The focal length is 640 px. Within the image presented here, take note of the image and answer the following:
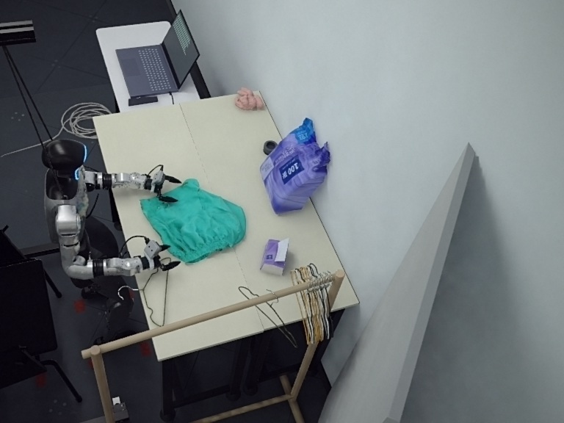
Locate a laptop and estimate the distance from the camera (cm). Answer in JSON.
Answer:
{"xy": [176, 53], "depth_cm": 328.9}

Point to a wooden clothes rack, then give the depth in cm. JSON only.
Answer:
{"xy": [95, 353], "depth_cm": 186.4}

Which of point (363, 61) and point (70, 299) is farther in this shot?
point (70, 299)

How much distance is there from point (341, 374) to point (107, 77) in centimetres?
249.0

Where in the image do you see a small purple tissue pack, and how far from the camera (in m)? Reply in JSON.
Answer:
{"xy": [272, 263], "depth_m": 2.456}

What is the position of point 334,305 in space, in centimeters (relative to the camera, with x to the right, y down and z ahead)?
(20.3, 36.1, 245.7)

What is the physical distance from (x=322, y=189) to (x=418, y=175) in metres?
0.767

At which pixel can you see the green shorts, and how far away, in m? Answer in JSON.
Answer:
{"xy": [206, 215], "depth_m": 2.552}

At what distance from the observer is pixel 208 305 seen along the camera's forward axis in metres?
2.382

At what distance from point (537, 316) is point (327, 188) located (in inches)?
46.07

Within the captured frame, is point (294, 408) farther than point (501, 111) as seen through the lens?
Yes

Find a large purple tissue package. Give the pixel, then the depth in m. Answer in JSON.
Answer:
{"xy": [283, 186], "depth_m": 2.584}

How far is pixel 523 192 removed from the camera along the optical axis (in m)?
1.471

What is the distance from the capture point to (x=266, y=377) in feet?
9.674

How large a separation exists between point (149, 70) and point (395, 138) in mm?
1761

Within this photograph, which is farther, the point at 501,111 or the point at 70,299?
the point at 70,299

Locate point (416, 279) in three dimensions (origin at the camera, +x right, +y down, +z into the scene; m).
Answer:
(0.326, 0.165, 1.548)

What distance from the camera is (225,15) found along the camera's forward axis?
11.078ft

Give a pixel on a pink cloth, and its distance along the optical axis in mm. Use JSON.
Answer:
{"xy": [240, 103], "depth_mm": 2987}

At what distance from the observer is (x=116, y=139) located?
2788 millimetres

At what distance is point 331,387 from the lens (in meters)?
2.996

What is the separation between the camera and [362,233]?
2.333 m

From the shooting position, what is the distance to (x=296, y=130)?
8.546 ft
